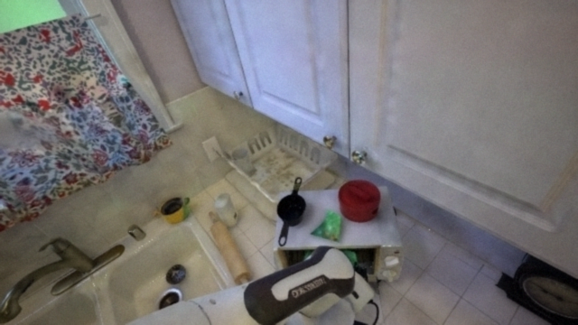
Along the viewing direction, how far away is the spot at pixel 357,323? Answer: 61.6 centimeters
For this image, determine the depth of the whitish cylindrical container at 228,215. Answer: 103.5 centimeters
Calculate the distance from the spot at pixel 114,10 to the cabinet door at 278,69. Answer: 58.5 centimeters
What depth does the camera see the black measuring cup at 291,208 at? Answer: 83.3 centimeters
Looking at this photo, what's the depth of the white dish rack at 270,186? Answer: 120.2 centimeters
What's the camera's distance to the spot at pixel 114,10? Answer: 78.2 centimeters
